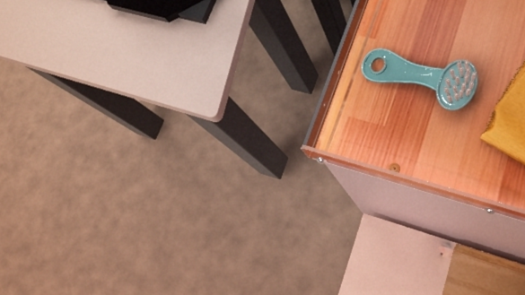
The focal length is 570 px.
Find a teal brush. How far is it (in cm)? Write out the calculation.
Location: (450, 84)
Edges: (362, 71), (476, 87)
Span in pixels = √((476 - 362)² + (87 - 71)²) = 115 px
True span ≈ 9.2 cm
Distance from the camera = focal length × true span / span in pixels = 570 × 9.2 / 115 = 45.6 cm
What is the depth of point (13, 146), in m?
1.074
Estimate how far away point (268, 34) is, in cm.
78.7
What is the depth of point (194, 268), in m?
0.915
